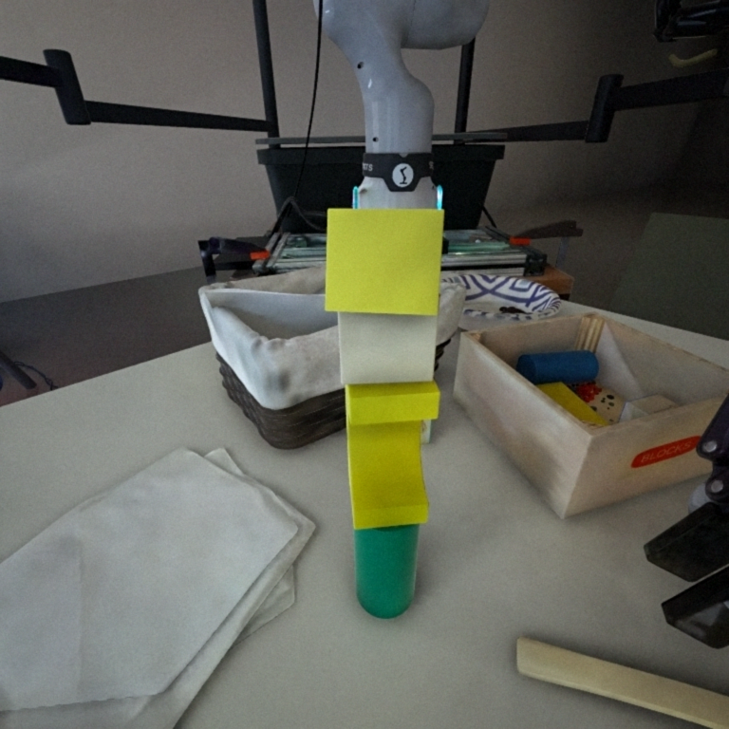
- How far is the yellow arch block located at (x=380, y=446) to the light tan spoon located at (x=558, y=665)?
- 11.5 cm.
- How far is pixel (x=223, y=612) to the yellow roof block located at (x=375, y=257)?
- 17.3 cm.
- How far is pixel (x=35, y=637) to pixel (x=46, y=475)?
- 12.3 cm.
